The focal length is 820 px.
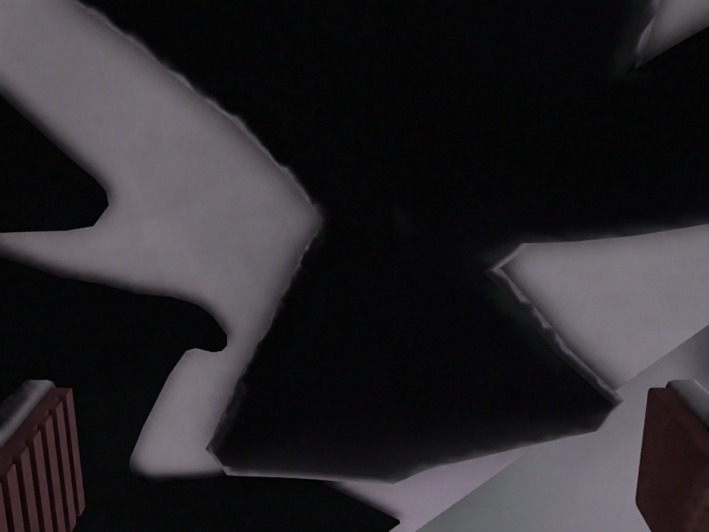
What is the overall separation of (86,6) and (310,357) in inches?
2.69

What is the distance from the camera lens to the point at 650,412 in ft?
0.378

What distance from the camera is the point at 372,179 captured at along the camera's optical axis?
0.120 meters

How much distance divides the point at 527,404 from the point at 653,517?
1.74 inches

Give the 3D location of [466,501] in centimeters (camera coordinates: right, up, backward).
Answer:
(8.5, -17.8, -62.0)

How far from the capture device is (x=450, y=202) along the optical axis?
4.88 inches

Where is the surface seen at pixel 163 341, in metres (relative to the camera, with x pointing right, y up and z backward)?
(-0.034, -0.013, -0.146)

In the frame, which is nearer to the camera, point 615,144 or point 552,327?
point 615,144

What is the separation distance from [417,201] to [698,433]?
0.050 m

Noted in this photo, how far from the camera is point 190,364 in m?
0.154

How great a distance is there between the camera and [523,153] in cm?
11.9

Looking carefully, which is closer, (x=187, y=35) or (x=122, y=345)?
(x=187, y=35)

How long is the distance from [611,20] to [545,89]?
1.2 centimetres

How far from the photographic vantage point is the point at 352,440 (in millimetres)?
159

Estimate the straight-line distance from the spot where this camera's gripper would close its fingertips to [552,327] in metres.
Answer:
0.043

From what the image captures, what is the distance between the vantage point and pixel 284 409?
152 mm

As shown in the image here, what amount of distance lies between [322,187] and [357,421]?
0.174 ft

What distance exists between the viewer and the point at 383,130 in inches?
4.52

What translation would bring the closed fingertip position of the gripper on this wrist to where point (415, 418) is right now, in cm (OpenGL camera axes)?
(1.1, -0.7, -2.3)

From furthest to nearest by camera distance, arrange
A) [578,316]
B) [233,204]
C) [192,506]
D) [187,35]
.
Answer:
[192,506] > [578,316] > [233,204] > [187,35]

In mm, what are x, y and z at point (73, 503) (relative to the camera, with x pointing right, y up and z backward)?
(-40, -34, -116)

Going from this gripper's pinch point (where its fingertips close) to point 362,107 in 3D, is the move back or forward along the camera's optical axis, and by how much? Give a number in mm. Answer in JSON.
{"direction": "back", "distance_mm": 20}

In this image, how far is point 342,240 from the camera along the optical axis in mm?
128

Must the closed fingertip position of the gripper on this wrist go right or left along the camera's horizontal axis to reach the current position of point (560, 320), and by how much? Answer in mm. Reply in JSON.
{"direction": "right", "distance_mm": 38}

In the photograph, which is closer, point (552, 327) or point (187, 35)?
point (187, 35)

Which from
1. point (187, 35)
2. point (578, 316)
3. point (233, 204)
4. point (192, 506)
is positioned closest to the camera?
point (187, 35)

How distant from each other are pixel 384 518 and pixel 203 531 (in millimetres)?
41
